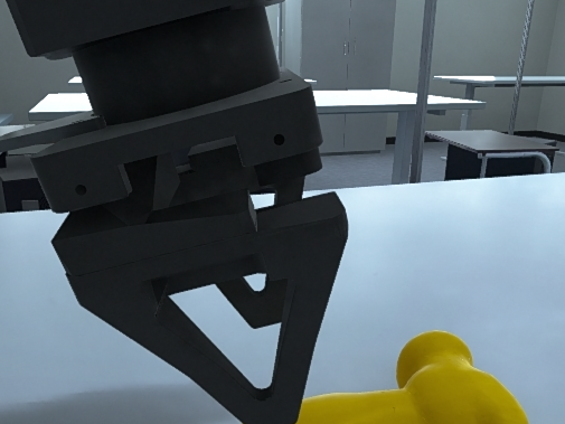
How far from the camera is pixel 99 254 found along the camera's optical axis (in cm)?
11.5

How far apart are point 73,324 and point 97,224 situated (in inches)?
9.04

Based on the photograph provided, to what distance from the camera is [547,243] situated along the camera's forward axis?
467 millimetres

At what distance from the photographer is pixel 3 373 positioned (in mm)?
267

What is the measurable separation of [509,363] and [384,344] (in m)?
0.07

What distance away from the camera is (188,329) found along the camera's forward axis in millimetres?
139

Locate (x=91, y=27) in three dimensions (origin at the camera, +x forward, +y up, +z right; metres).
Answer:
(0.115, 0.041, -0.042)

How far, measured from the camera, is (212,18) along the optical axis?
0.421 ft

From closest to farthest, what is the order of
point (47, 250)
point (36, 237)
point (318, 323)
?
point (318, 323), point (47, 250), point (36, 237)

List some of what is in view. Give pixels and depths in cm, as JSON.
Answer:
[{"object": "yellow toy hammer", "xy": [441, 401], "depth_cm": 19.4}]

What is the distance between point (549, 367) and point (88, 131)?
26.5cm

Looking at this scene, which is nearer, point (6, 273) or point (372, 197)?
point (6, 273)

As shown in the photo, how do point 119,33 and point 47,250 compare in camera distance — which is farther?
point 47,250

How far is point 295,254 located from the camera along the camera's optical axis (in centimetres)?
11.9

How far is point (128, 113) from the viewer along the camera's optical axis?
5.27 inches

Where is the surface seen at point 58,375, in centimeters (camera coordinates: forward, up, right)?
(26.6, -8.7, -11.8)

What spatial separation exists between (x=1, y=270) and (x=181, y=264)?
0.34m

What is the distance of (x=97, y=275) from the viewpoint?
11.6cm
